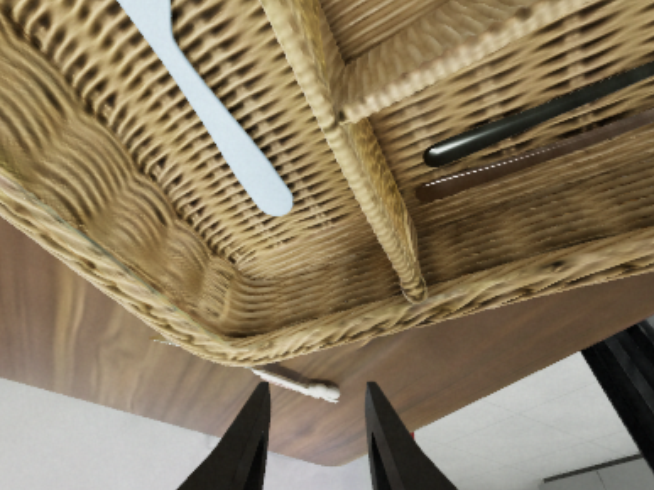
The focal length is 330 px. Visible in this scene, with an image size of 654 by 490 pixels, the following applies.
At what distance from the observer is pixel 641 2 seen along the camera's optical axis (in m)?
0.121

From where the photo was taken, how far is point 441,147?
0.504 ft

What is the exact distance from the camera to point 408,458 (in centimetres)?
7.8

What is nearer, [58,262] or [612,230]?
[612,230]

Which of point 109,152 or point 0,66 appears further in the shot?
point 109,152

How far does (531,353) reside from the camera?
273mm

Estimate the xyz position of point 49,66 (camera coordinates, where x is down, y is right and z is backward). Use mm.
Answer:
(-76, -118, -137)

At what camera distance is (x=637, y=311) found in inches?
9.21

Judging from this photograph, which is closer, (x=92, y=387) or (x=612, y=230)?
(x=612, y=230)

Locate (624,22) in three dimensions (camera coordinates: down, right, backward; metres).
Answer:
(-0.083, 0.110, -0.125)

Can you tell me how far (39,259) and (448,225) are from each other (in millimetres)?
282

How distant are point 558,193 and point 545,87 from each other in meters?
0.050

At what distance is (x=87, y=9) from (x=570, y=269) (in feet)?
0.704

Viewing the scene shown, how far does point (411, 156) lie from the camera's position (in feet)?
0.538

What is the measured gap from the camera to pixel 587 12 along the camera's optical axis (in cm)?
12.4

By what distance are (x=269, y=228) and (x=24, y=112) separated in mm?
117

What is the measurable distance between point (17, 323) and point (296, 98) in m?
0.332

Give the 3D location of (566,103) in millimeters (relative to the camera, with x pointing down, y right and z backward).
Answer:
(-58, 98, -137)

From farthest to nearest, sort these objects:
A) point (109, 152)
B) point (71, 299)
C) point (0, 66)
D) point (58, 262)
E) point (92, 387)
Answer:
point (92, 387) → point (71, 299) → point (58, 262) → point (109, 152) → point (0, 66)

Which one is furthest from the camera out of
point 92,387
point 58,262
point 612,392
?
point 612,392

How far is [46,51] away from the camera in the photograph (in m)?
0.137

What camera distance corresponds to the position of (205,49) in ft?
0.448

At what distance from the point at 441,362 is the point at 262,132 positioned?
24.2 cm
